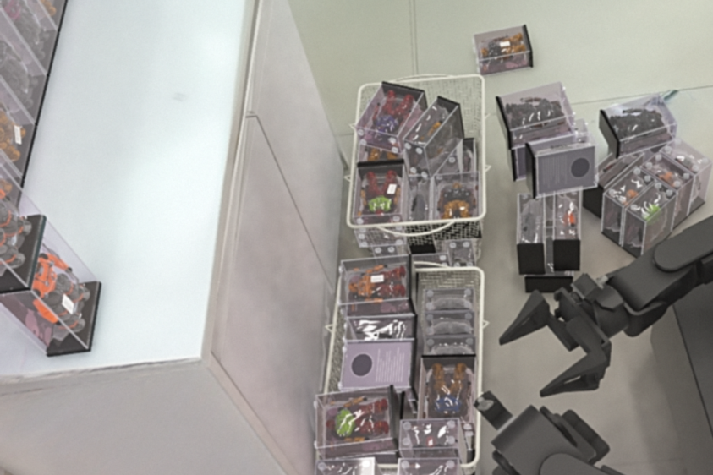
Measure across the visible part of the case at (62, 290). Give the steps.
Real span ≈ 9.4 cm
Edge pixels: (23, 333), (86, 266)
Apparent span = sqrt((86 - 23)^2 + (333 - 266)^2) = 92 px
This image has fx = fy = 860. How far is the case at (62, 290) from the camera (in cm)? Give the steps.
Distance = focal length * real span / apparent span = 860 * 9.4 / 92 = 87.9 cm
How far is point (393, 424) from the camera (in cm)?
120.6
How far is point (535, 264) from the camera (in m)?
1.482
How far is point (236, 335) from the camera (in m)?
0.974
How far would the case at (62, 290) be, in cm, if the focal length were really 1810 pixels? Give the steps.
Distance = focal length * real span / apparent span = 1810 * 9.4 / 92 = 184.9 cm
